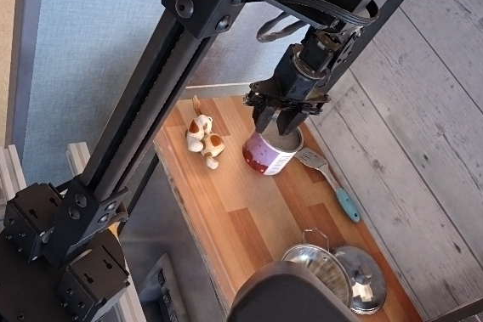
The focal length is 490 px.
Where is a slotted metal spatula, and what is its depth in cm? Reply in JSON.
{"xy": [312, 161], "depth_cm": 67.6}
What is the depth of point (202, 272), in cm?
55.6
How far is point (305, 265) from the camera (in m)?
0.579
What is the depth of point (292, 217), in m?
0.621
